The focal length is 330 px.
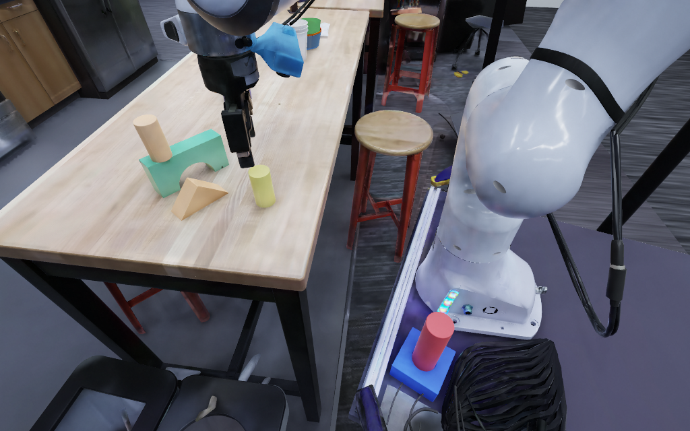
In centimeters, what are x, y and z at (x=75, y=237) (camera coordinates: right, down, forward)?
(-47.2, 3.8, 58.2)

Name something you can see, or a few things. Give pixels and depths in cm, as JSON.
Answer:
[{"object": "red cylinder", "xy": [441, 335], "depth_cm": 42.4}, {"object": "orange triangular block", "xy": [182, 207], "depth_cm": 61.4}, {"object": "orange cylinder", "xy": [149, 128], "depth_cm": 56.5}, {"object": "stool", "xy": [388, 123], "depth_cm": 144.9}, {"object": "blue block", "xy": [400, 368], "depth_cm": 50.4}, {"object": "yellow cylinder", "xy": [263, 178], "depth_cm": 59.1}]

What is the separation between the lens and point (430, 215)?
74.8 centimetres

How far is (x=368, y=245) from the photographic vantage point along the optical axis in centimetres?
185.3

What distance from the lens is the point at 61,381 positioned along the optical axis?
1.334m

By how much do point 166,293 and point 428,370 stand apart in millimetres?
1508

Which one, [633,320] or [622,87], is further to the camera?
[633,320]

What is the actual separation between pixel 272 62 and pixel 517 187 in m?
0.321

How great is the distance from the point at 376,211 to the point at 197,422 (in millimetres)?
1176

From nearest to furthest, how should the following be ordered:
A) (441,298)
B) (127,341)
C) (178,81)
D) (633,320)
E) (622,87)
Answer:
(622,87), (441,298), (633,320), (127,341), (178,81)

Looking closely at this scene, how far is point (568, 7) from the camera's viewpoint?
0.301 metres

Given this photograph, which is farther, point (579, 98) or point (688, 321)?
point (688, 321)

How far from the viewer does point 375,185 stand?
221.8cm

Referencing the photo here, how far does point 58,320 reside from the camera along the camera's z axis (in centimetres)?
151.6

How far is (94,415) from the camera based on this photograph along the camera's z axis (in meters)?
0.909

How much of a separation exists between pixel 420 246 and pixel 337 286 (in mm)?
1041

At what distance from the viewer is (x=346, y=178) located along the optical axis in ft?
7.437

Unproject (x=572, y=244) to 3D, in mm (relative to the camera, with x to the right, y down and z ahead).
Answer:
(499, 63, 729)
